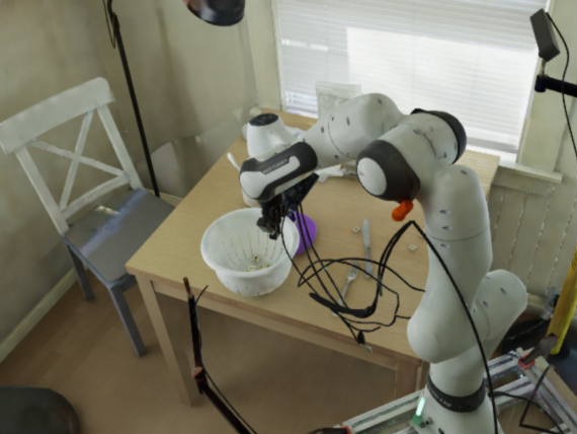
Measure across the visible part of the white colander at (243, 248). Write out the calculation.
True size ≈ 25.6 cm
Edges: (220, 217), (273, 289)
Apparent size = √((273 − 220)² + (289 − 217)²) = 89 px
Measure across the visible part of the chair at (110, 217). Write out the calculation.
True size ≈ 39.0 cm
Edges: (63, 243), (154, 194)
Apparent size = √((154 − 63)² + (243 − 194)²) = 103 px
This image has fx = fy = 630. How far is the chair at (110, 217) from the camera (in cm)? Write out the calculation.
Distance = focal length × true size ÷ apparent size = 630 × 39.0 ÷ 103 = 238.5 cm
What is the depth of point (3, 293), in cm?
249.4
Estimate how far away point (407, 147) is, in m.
1.04
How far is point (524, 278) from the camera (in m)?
2.53
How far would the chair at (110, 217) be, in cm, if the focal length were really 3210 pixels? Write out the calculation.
Distance = focal length × true size ÷ apparent size = 3210 × 39.0 ÷ 103 = 1215.4 cm
